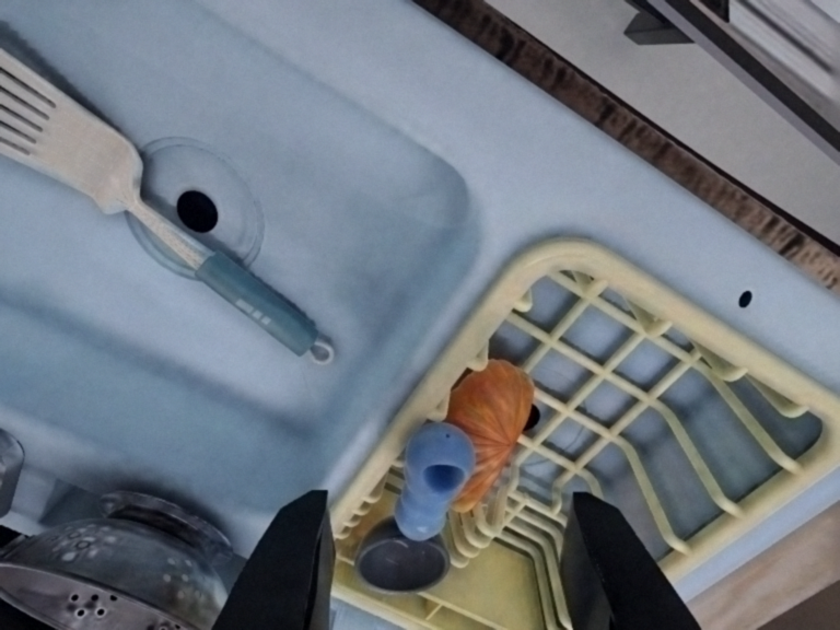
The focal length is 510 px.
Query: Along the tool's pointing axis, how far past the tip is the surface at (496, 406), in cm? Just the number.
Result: 6.6
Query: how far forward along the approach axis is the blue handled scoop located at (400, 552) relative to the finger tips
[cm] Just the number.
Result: 5.7
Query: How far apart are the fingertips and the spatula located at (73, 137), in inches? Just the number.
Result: 8.0
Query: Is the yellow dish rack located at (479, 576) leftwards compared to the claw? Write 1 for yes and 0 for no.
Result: 0
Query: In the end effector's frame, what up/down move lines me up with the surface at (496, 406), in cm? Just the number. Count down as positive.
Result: 1.8
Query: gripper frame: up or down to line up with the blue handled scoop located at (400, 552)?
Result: down
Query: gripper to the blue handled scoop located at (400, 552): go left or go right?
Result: left
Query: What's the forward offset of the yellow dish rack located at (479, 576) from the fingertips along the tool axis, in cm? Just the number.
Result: 6.5
